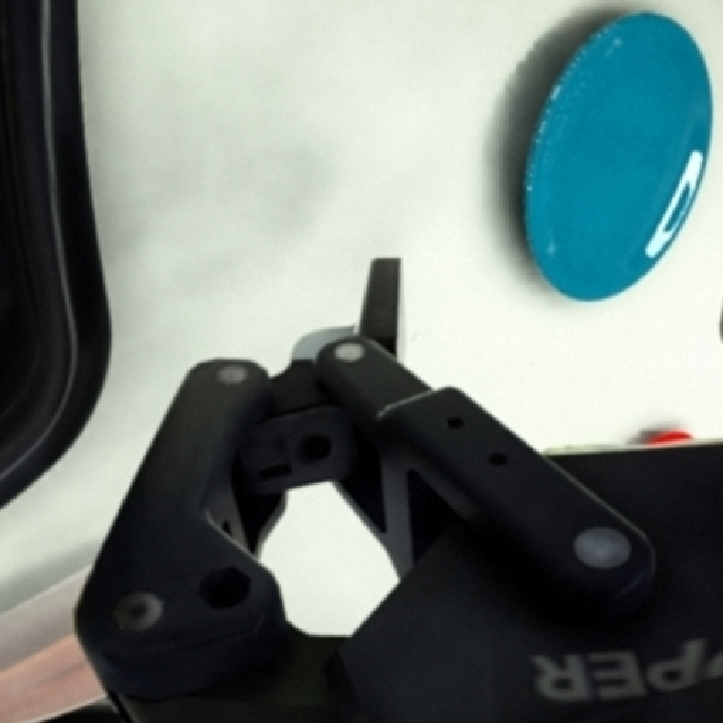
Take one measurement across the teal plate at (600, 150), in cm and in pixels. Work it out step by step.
Physical size ≈ 9.7 cm
Edges: (571, 298), (665, 15)
Apparent size = √((665 − 571)² + (298 − 15)²) = 298 px
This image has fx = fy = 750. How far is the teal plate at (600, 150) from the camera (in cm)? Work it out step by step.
Depth = focal length × physical size ÷ apparent size = 750 × 9.7 ÷ 298 = 24.4 cm
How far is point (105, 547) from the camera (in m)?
0.078
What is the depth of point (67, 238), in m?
0.122
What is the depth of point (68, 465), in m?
0.168
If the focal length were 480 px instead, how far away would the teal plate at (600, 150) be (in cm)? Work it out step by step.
Depth = focal length × physical size ÷ apparent size = 480 × 9.7 ÷ 298 = 15.6 cm
